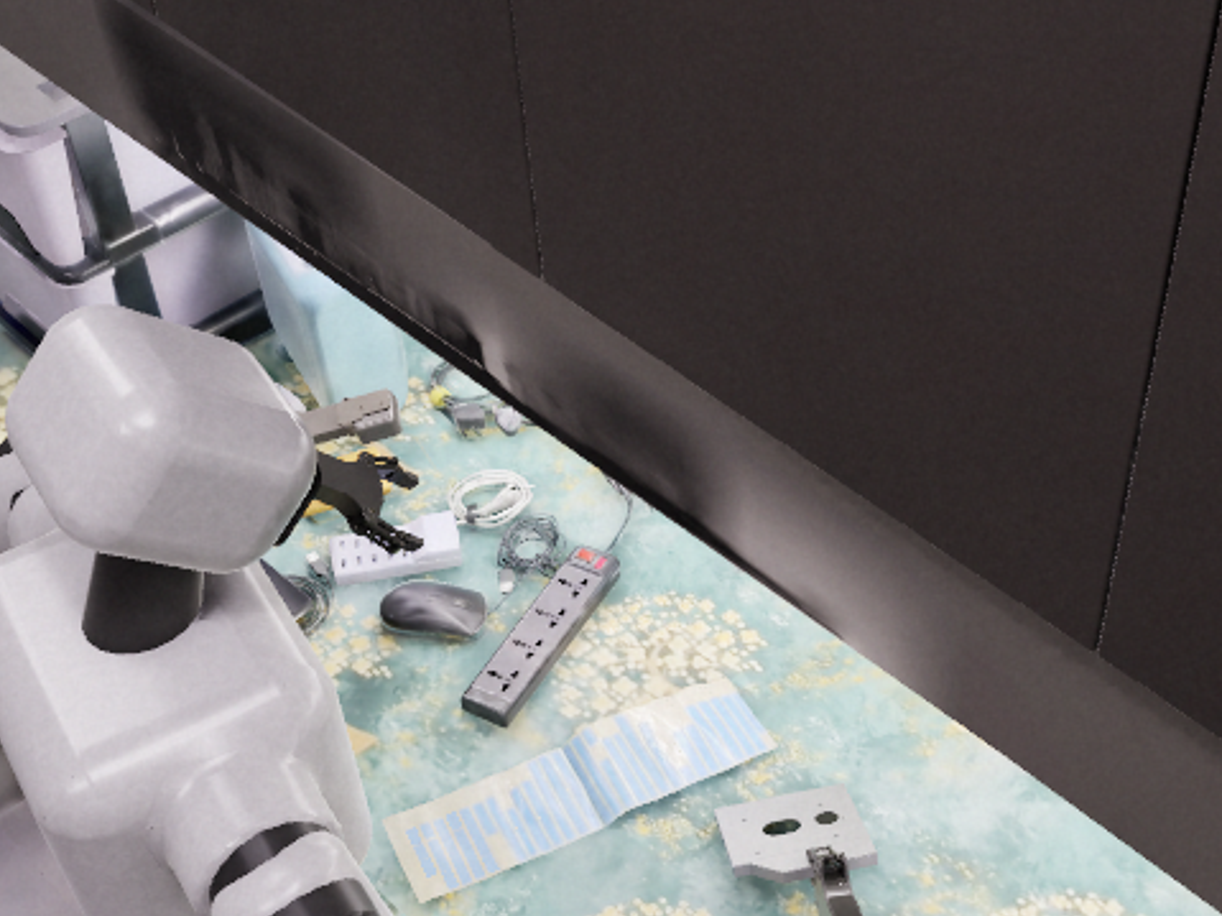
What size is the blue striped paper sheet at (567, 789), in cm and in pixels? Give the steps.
Actual span ≈ 36.4 cm
Edge pixels: (403, 865), (747, 706)
Apparent span = sqrt((747 - 403)^2 + (865 - 706)^2) = 379 px
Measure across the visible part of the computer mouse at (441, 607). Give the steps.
Actual span ≈ 11.0 cm
Edge pixels: (380, 601), (486, 612)
Apparent span = sqrt((486 - 380)^2 + (612 - 601)^2) = 107 px
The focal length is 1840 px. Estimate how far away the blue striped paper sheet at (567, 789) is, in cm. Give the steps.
Distance = focal length * actual span / apparent span = 1840 * 36.4 / 379 = 176.7 cm
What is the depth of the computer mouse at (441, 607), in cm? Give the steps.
Distance = focal length * actual span / apparent span = 1840 * 11.0 / 107 = 189.2 cm
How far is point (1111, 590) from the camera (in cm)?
94.3
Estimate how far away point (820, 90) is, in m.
0.898
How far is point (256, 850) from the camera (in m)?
1.111
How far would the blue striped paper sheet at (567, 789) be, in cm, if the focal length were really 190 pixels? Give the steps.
Distance = focal length * actual span / apparent span = 190 * 36.4 / 379 = 18.2 cm
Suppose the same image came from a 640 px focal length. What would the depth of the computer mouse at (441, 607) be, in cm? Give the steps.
Distance = focal length * actual span / apparent span = 640 * 11.0 / 107 = 65.8 cm
